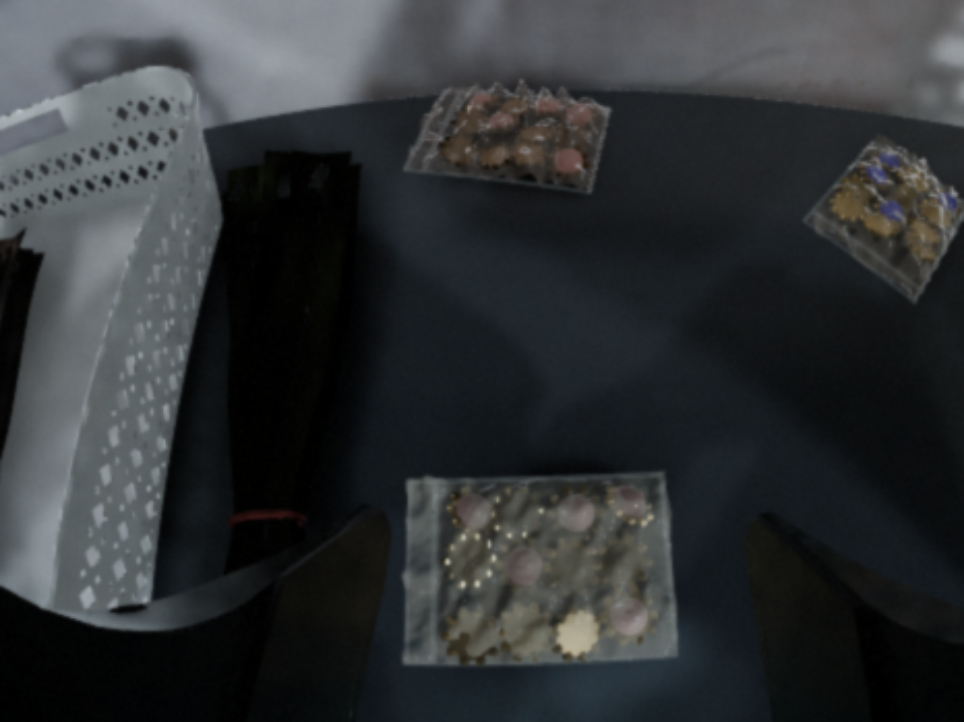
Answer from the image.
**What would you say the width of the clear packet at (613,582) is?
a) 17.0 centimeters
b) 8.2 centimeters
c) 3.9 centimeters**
b) 8.2 centimeters

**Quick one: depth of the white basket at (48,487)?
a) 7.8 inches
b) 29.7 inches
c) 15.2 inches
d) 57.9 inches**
a) 7.8 inches

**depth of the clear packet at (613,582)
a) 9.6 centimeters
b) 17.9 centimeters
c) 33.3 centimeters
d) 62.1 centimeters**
b) 17.9 centimeters

